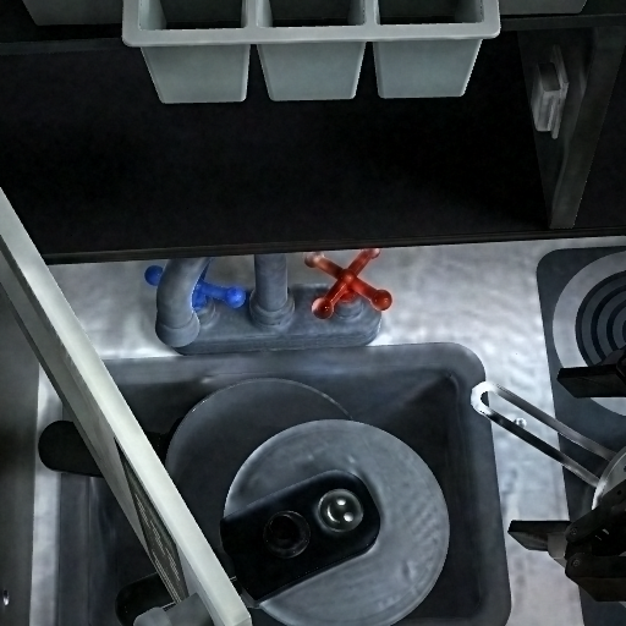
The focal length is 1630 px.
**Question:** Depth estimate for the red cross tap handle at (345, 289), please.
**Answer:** 945 millimeters, roughly.

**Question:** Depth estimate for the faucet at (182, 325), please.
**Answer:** 865 millimeters, roughly.

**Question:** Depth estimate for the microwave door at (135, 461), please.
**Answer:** 573 millimeters, roughly.

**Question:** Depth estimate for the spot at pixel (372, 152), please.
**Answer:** 810 millimeters, roughly.

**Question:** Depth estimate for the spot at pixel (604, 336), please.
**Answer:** 993 millimeters, roughly.

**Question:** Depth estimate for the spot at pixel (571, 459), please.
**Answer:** 928 millimeters, roughly.

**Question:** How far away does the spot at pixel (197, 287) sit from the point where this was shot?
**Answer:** Roughly 942 millimeters.

